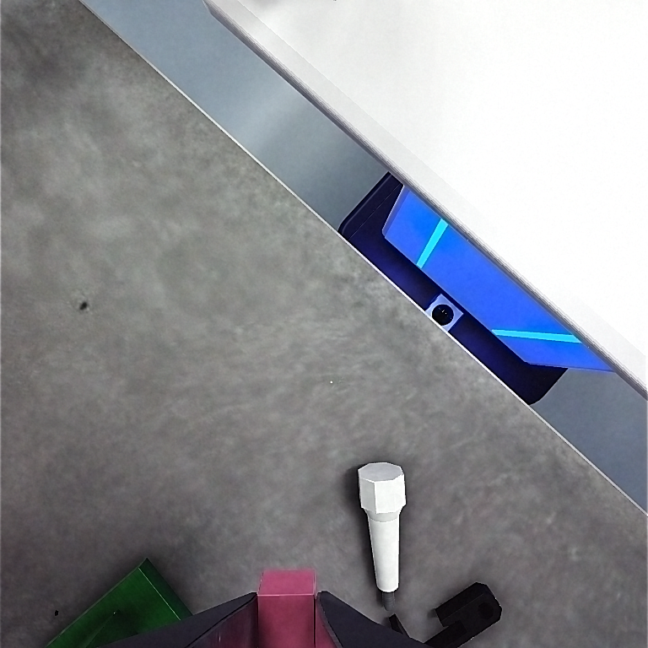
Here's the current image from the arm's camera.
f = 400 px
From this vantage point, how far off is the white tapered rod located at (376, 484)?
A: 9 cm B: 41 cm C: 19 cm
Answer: C
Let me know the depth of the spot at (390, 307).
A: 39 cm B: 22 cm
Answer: B
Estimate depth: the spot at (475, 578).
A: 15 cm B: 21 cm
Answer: B
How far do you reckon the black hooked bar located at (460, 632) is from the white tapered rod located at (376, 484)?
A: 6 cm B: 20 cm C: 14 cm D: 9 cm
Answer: D
